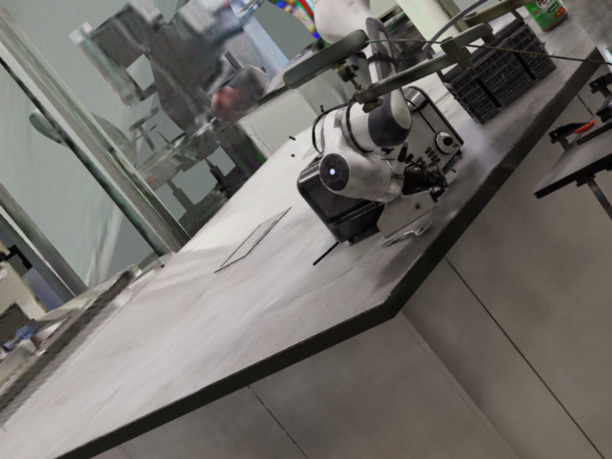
<question>Find the distance between the spot at x=532, y=316 and the camera. [meters] Answer in a sentence.</question>
<answer>That's 4.85 m.</answer>
<question>Find the distance between the spot at x=342, y=0 and the camera. [meters] Answer in a sentence.</question>
<answer>That's 4.23 m.</answer>
<question>Find the distance between the spot at x=245, y=397 and the camera. [meters] Answer in a sentence.</question>
<answer>That's 5.03 m.</answer>
<question>Find the distance between the spot at x=607, y=312 and the camera. [meters] Answer in a sentence.</question>
<answer>That's 5.01 m.</answer>
<question>Find the distance between the spot at x=312, y=178 and the camera. [meters] Answer in a sentence.</question>
<answer>That's 4.64 m.</answer>
<question>Find the distance between the spot at x=278, y=245 and the camera. [meters] Answer in a sentence.</question>
<answer>That's 5.26 m.</answer>
